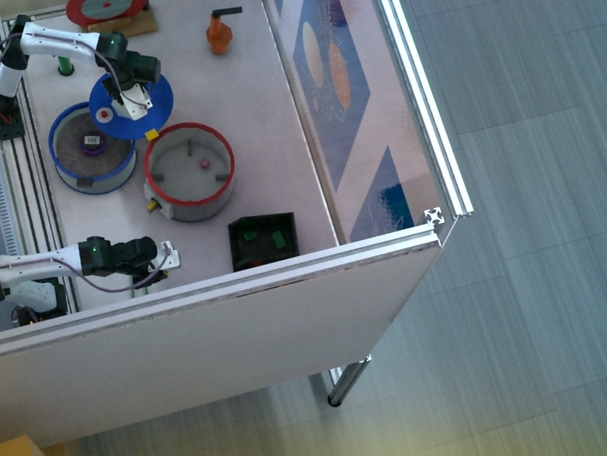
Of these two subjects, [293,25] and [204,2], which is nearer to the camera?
[293,25]

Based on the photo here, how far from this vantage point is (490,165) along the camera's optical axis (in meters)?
4.052

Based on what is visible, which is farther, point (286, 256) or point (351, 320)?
point (286, 256)

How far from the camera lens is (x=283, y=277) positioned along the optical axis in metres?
2.020

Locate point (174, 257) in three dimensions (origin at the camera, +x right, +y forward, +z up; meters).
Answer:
(-0.307, 2.656, -0.070)

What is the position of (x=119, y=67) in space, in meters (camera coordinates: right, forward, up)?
(-0.440, 2.681, 0.384)

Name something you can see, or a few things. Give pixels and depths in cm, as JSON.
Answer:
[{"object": "tub", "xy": [98, 182], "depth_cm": 296.4}]

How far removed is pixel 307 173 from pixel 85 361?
1.162 m

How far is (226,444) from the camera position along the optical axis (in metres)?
3.633

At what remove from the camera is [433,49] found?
13.743ft

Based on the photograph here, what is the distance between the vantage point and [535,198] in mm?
4026

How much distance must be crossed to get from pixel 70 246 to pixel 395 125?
0.803 meters

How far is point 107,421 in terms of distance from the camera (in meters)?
2.788

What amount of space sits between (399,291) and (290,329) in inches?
9.73

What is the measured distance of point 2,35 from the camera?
317.1cm

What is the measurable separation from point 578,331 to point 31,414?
2118mm

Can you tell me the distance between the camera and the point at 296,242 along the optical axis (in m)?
2.969
